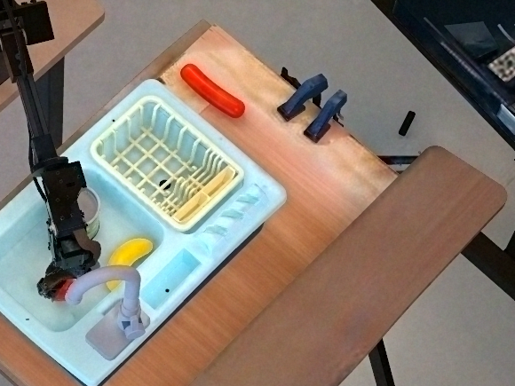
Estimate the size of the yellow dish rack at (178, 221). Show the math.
Real size: about 18.1 cm
Edge pixels: (117, 119), (215, 204)
Apparent size = sqrt((215 - 117)^2 + (204 - 119)^2) = 130 px
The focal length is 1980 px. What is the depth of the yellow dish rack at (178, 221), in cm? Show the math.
Distance = focal length * real size / apparent size = 1980 * 18.1 / 130 = 275.7 cm
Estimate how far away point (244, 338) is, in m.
2.55
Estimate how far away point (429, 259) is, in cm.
261.4
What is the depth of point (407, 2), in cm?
295.8
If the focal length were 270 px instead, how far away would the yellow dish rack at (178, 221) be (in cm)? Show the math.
Distance = focal length * real size / apparent size = 270 * 18.1 / 130 = 37.6 cm
